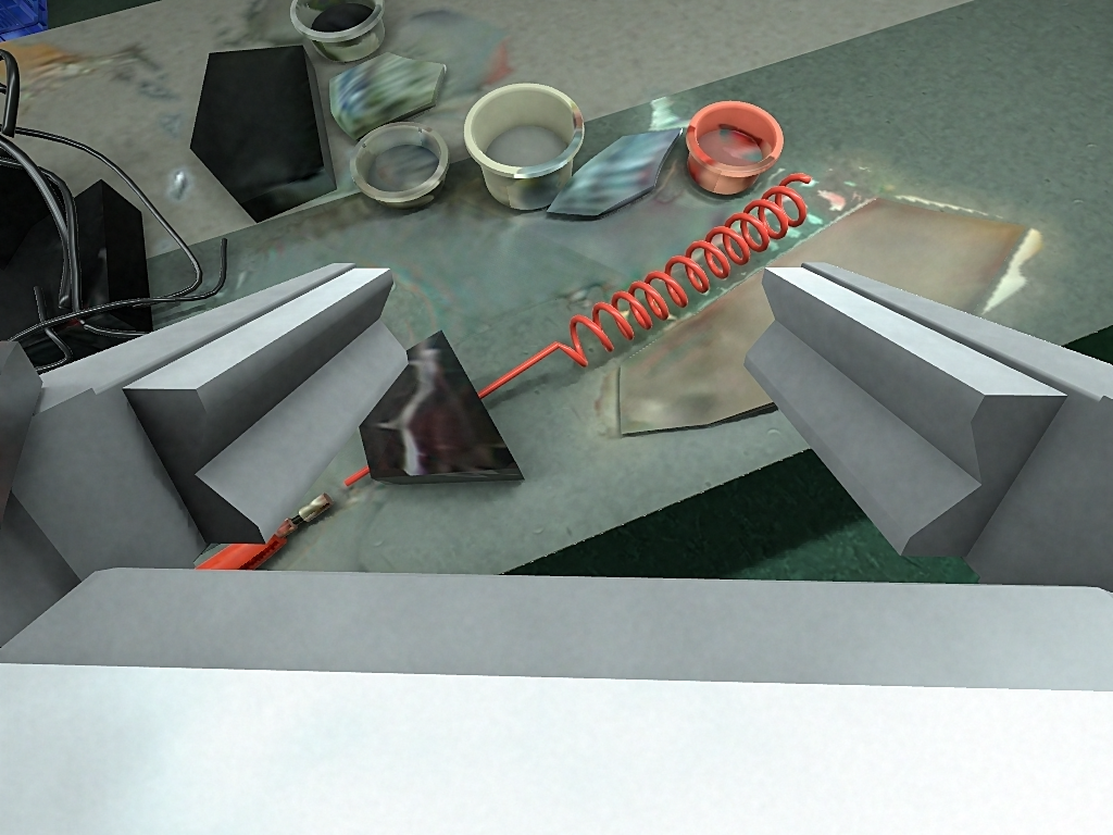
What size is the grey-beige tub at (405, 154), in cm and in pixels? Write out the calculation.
Physical size: about 14.9 cm
Opposite edges: (354, 148), (444, 178)
Size in pixels = sqrt((444 - 354)^2 + (178 - 148)^2) = 95 px
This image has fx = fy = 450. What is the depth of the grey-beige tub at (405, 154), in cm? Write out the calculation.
Distance = focal length * physical size / size in pixels = 450 * 14.9 / 95 = 70.6 cm
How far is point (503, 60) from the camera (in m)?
0.797
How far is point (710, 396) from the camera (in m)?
0.580
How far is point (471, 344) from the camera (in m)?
0.629
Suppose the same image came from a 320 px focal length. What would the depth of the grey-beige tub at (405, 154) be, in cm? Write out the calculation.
Distance = focal length * physical size / size in pixels = 320 * 14.9 / 95 = 50.2 cm
